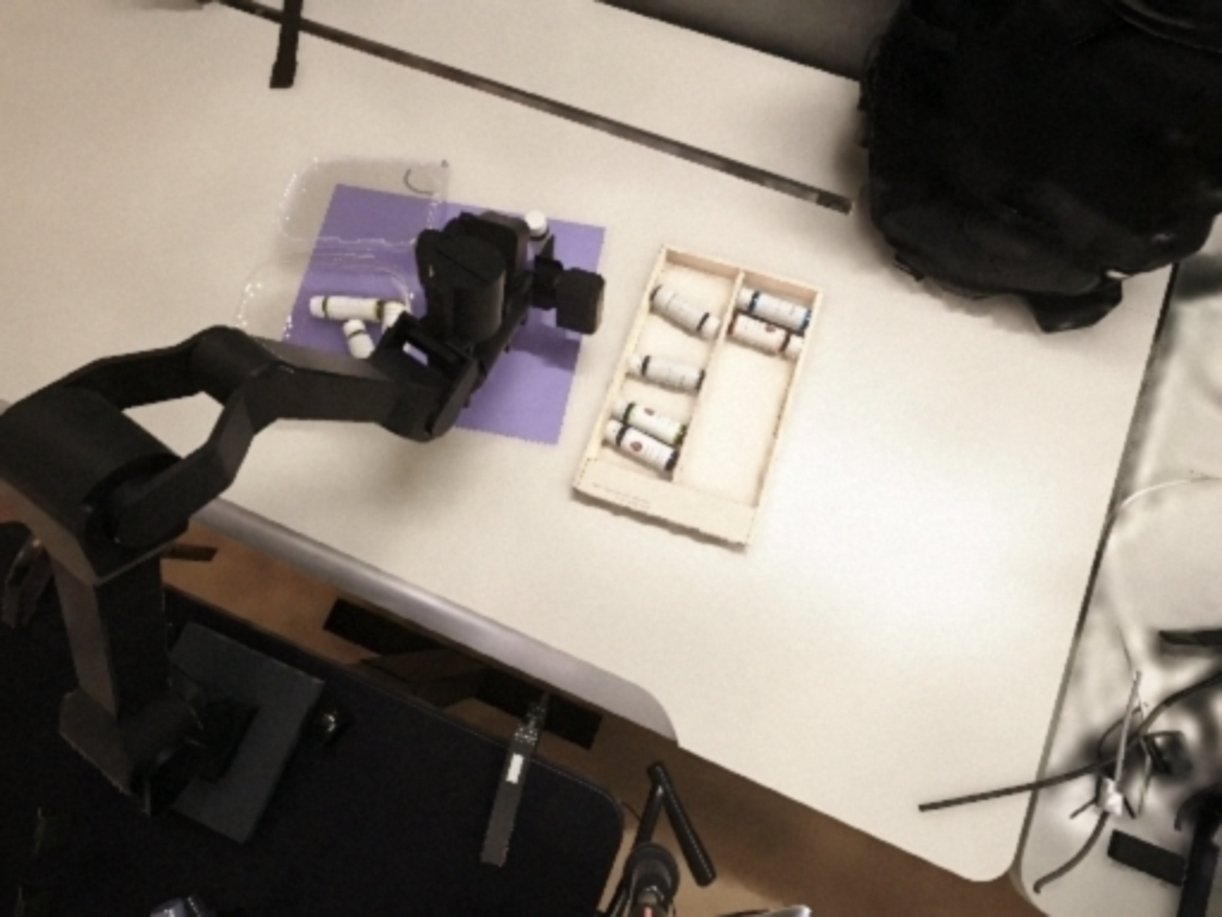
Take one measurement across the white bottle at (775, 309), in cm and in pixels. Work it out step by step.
Actual span ≈ 6.5 cm
Opposite edges: (749, 300), (808, 321)
Span in pixels = √((808 − 749)² + (321 − 300)²) = 63 px
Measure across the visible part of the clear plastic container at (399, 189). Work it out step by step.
Actual span ≈ 18.0 cm
Opposite edges: (281, 198), (443, 206)
Span in pixels = √((443 − 281)² + (206 − 198)²) = 162 px
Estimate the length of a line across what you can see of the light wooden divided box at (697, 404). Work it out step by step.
Actual span ≈ 28.5 cm
Opposite edges: (661, 518), (742, 265)
Span in pixels = √((742 − 661)² + (518 − 265)²) = 266 px
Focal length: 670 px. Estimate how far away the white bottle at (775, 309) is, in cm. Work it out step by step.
Depth = focal length × actual span ÷ span in pixels = 670 × 6.5 ÷ 63 = 69.1 cm
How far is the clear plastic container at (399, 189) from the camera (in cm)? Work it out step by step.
Depth = focal length × actual span ÷ span in pixels = 670 × 18.0 ÷ 162 = 74.4 cm
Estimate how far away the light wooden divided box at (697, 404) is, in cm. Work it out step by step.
Depth = focal length × actual span ÷ span in pixels = 670 × 28.5 ÷ 266 = 71.8 cm
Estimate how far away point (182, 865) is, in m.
0.590
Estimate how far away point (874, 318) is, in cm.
72.1
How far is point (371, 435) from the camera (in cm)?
71.6
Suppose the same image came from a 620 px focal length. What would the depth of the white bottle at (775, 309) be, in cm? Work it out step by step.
Depth = focal length × actual span ÷ span in pixels = 620 × 6.5 ÷ 63 = 64.0 cm
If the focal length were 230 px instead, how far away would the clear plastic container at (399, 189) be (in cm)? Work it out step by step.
Depth = focal length × actual span ÷ span in pixels = 230 × 18.0 ÷ 162 = 25.6 cm
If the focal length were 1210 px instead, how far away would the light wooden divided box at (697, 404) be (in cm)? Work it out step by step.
Depth = focal length × actual span ÷ span in pixels = 1210 × 28.5 ÷ 266 = 129.6 cm
